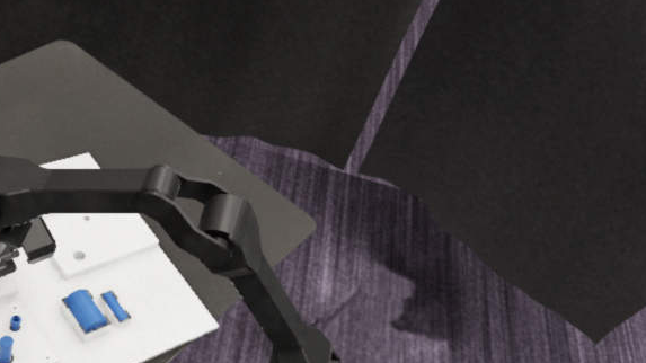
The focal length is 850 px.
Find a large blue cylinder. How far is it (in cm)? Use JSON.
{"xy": [86, 317], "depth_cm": 115.9}
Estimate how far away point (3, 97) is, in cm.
141.9
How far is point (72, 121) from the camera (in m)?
1.442
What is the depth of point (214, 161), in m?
1.506
